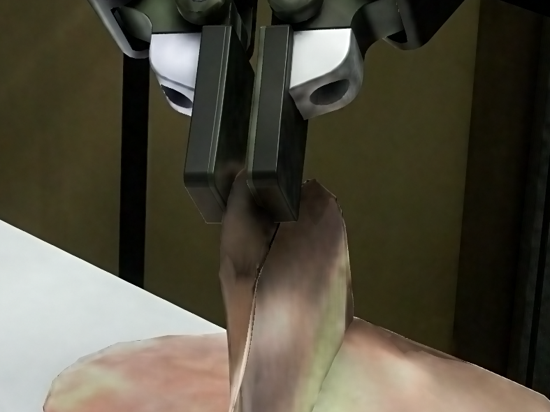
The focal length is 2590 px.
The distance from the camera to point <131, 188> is 127cm.
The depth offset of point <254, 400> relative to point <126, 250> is -73cm.
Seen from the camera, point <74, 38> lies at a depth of 187cm.
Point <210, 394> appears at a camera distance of 69cm.
